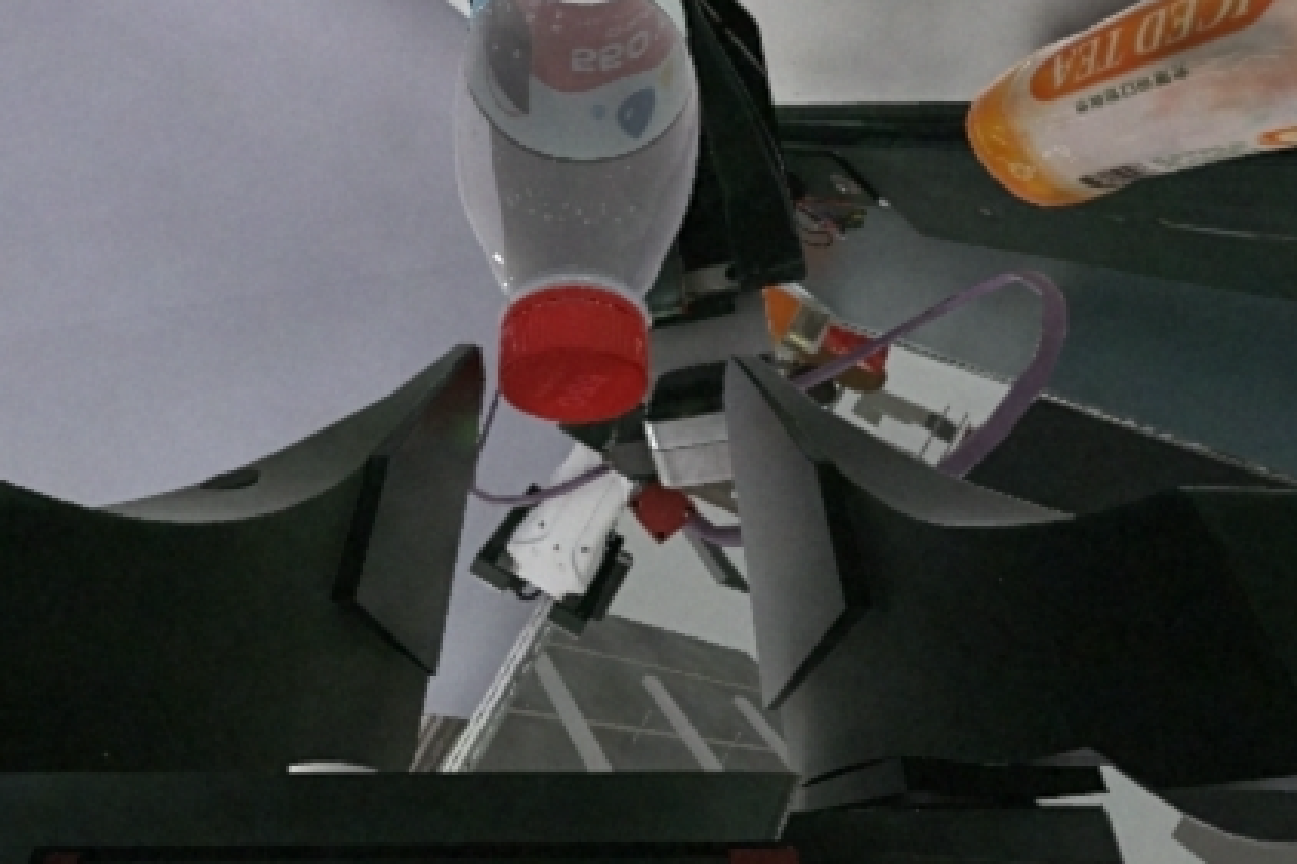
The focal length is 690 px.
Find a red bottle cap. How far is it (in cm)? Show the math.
Pixel: (582, 339)
Endpoints: (497, 353), (648, 353)
Apparent size = 648 - 497 = 151 px
Real size ≈ 3.0 cm
Depth = focal length × real size / apparent size = 690 × 3.0 / 151 = 13.7 cm
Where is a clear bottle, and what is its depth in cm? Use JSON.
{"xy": [560, 198], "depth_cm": 14.3}
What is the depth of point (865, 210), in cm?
59.0
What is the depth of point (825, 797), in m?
0.096
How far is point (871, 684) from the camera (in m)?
0.078
